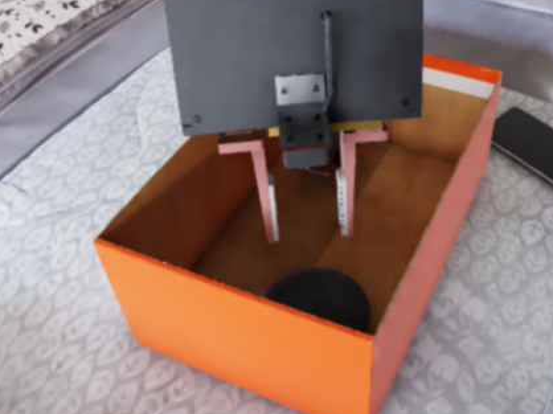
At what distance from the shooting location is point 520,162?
1.781ft

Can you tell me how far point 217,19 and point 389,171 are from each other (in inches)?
10.74

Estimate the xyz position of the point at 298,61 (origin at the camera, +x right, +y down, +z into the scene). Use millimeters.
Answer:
(11, -81, 337)

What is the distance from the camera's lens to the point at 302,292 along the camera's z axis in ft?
1.36

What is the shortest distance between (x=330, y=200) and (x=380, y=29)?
22.2cm

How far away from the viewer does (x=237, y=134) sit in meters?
0.38

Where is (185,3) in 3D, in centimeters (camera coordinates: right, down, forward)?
(-5.0, -11.1, 32.1)

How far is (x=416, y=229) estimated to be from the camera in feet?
1.63

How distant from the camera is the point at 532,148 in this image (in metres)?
0.55

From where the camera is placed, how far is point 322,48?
1.094 feet

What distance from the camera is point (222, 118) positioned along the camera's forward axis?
352mm

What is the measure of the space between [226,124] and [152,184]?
0.282 feet

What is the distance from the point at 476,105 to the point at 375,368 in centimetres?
28.1

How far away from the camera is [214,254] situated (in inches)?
19.51

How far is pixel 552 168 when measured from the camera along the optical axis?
0.53m

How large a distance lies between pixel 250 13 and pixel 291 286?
0.616ft

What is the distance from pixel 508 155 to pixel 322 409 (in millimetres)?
318

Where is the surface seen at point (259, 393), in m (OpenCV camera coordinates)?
(-0.012, 0.124, 0.397)
